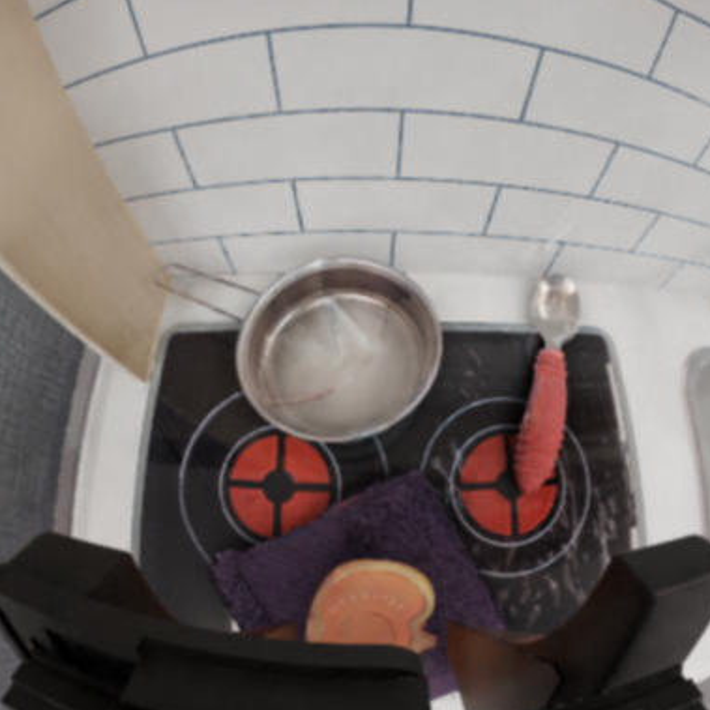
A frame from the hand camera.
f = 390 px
1. Work out how far left or right the silver pot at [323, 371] is from the claw. [inches] No need to be exact. Format: JSON Use signs: + is left.
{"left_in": 1}
2. Which is in closer range of the fingertips, the surface at [418, 12] or the spoon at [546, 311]? Format: JSON
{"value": "spoon"}
3. Looking down from my wrist, is the surface at [641, 107] off to my left? Format: JSON
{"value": false}
4. What's the camera's distance to the surface at [188, 115]? [inches] No need to be exact. Format: JSON
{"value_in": 5}
5. what's the forward distance to the silver pot from the fingertips along the tool axis
[inches] No need to be exact. Format: JSON
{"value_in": 4}
